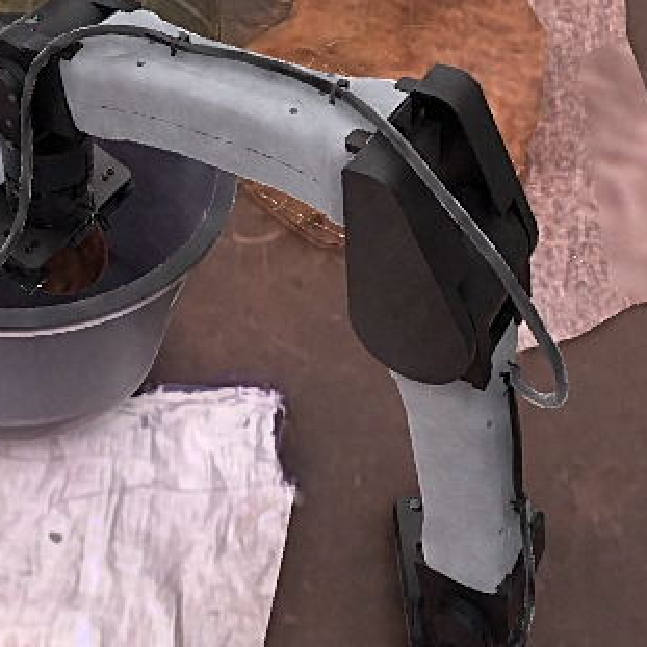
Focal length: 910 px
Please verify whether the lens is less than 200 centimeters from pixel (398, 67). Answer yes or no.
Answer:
yes
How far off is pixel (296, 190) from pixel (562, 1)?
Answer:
94 centimeters
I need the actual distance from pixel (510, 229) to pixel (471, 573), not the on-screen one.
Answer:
24 centimeters
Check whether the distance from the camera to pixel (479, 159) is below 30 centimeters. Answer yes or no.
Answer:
no
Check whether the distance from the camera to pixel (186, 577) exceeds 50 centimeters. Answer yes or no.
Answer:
yes
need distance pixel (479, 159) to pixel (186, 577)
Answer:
43 centimeters
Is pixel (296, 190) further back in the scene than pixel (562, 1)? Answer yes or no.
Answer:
no
